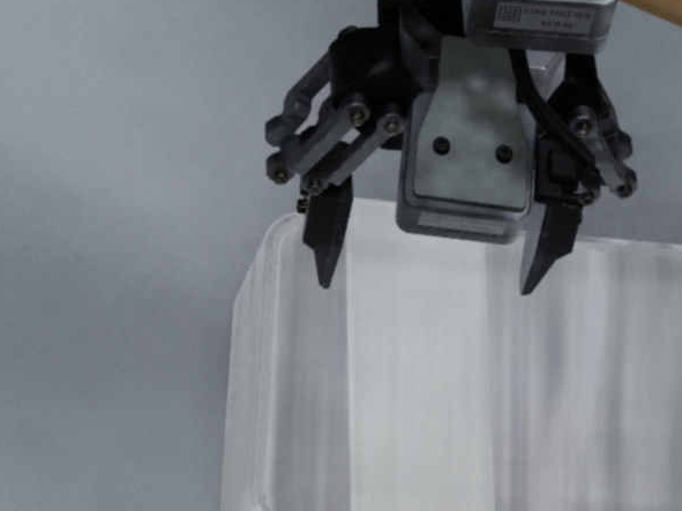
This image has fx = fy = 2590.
From where this photo was taken, how far away is the plastic divider at <395, 335>? Answer in cm. A rough figure will do.

97 cm

Is the spot at pixel <658, 130> in front of the spot at pixel <511, 89>, as seen from the camera? Reply YES or NO.

NO

Depth order question: does the spot at pixel <312, 192> come after the spot at pixel <172, 415> going away from the camera? Reply YES or NO.

NO

For the log: distance between the spot at pixel <158, 45> and the plastic divider at <395, 335>? Answer in cm. A rough figure will do.

20 cm

Give the 3D distance separating the spot at pixel <190, 438> and the spot at pixel <658, 130>. Answer in cm. A rough figure will do.

25 cm

What is the distance between the camera and the spot at pixel <154, 357>? Answer in cm. A rough figure will do.

106 cm

is the camera less than 50 cm away from the spot at pixel <190, 438>
Reply YES or NO.

NO

The spot at pixel <511, 89> is how far from the spot at pixel <154, 357>? Answer in cm. A rough figure will do.

28 cm

